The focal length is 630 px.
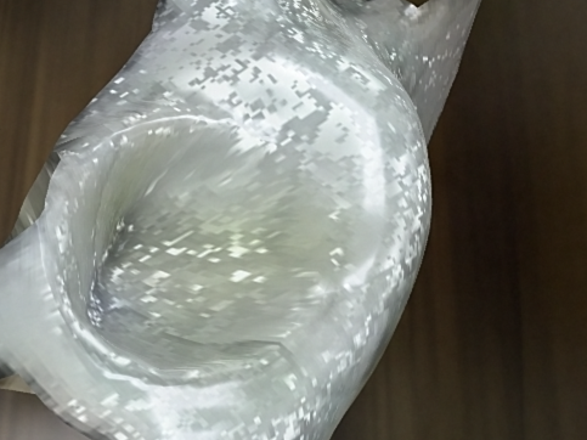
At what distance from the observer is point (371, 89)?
16.8 cm

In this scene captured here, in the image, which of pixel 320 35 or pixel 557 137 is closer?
pixel 320 35

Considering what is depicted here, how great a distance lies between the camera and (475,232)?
13.68 inches

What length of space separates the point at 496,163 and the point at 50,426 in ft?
0.888

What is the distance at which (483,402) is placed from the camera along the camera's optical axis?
31.2cm

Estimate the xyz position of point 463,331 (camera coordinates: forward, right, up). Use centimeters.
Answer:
(32.5, 8.4, -5.7)

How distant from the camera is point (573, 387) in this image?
0.321 m

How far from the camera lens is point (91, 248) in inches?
7.03

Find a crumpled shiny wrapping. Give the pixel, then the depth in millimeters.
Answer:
(150, 310), 178 millimeters

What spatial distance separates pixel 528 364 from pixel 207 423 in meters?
0.229

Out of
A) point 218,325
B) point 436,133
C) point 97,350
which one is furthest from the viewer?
point 436,133

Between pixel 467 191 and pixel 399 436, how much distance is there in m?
0.137

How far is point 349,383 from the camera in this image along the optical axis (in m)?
0.157

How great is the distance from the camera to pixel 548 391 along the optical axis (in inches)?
12.52

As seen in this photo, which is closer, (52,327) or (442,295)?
(52,327)

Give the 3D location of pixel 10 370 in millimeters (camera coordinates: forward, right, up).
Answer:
(152, -73, -39)

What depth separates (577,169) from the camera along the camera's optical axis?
0.370m

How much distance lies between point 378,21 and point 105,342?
13.9 cm
